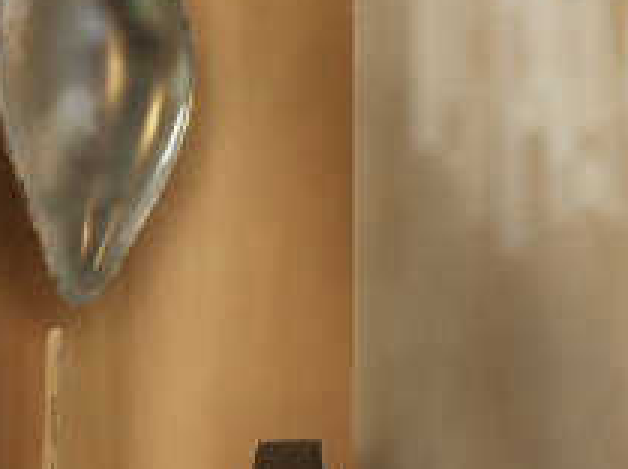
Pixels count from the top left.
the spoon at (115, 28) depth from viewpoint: 20.7 cm.
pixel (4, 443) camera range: 20.5 cm.
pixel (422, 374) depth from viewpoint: 16.2 cm.
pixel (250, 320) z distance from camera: 20.9 cm.
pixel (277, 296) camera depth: 21.0 cm.
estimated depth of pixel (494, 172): 16.5 cm.
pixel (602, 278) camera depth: 16.3 cm.
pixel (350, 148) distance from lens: 21.4 cm.
